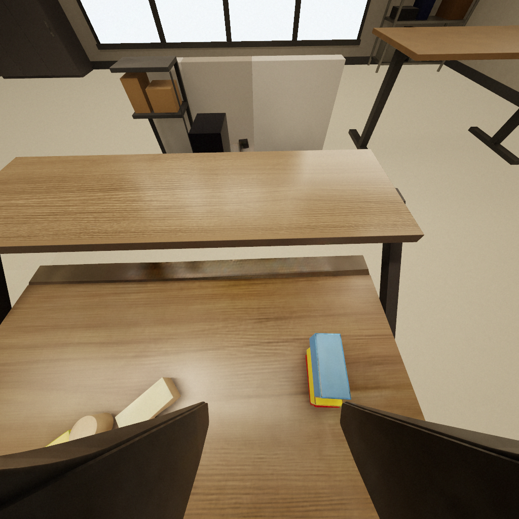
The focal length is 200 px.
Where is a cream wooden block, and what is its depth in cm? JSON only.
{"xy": [162, 398], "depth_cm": 24.1}
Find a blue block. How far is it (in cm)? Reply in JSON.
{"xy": [332, 354], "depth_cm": 21.2}
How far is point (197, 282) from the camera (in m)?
0.36
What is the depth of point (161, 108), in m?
1.23
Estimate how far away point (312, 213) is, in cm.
26.5
